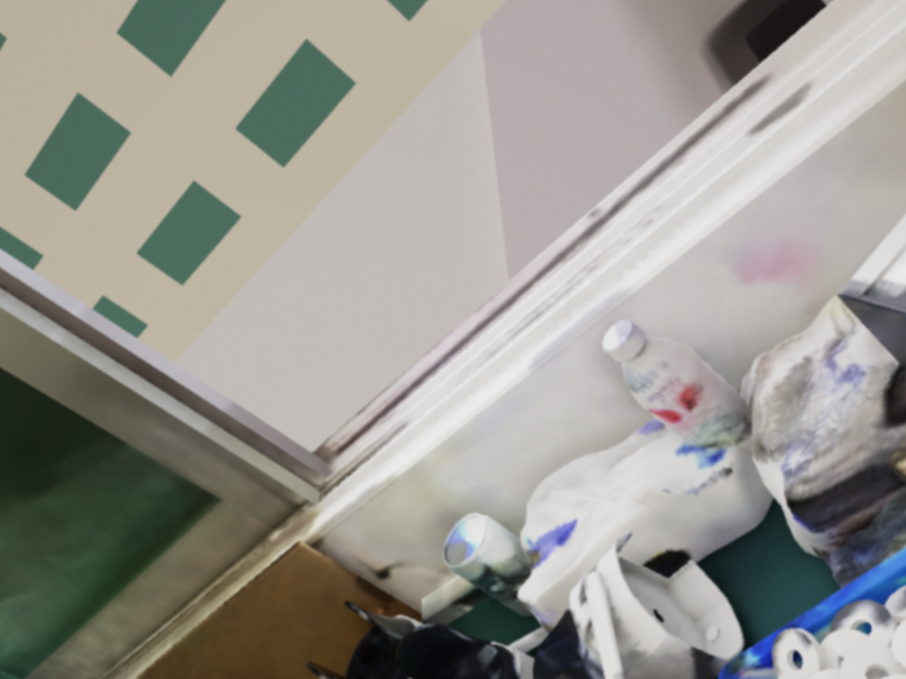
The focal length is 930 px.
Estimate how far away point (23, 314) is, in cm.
88.7
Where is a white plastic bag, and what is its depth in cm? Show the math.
Pixel: (831, 374)
Edge pixels: (758, 357), (891, 498)
Size in pixels = √((891 − 758)² + (498 − 357)²) = 194 px
Real size ≈ 15.5 cm
Depth = focal length × real size / size in pixels = 930 × 15.5 / 194 = 74.3 cm
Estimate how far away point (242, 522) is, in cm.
106.1
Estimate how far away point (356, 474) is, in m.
0.995
